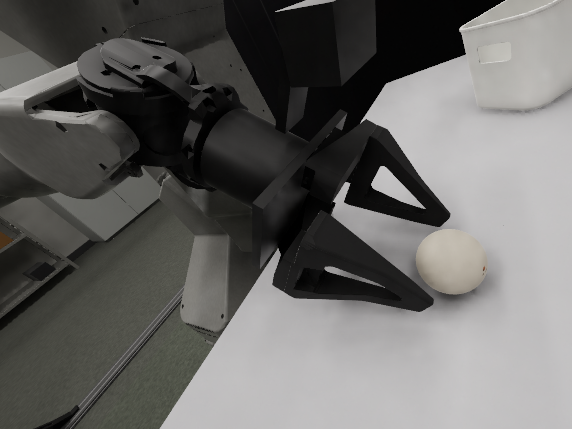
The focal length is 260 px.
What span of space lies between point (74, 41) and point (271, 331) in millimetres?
478

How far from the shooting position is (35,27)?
0.436 m

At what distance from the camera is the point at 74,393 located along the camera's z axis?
137.4cm

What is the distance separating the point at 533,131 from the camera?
8.78 inches

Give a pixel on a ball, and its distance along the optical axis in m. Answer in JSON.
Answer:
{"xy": [454, 252], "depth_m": 0.132}

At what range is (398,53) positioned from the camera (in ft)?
4.338

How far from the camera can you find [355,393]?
141mm

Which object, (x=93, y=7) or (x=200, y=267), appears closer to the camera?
(x=93, y=7)

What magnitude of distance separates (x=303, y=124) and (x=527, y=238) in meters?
1.994

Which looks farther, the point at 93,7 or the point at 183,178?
the point at 93,7

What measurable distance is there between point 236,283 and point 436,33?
1.420m

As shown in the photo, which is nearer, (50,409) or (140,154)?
(140,154)

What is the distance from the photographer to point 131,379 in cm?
123.4

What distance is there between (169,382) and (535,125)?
1346 mm

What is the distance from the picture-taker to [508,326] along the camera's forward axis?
0.122m

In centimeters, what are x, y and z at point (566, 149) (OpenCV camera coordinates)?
(23.6, -5.5, 18.7)

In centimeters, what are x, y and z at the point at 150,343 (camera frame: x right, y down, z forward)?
(-63.6, 63.2, 136.7)

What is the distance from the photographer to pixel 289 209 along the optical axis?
0.539 ft
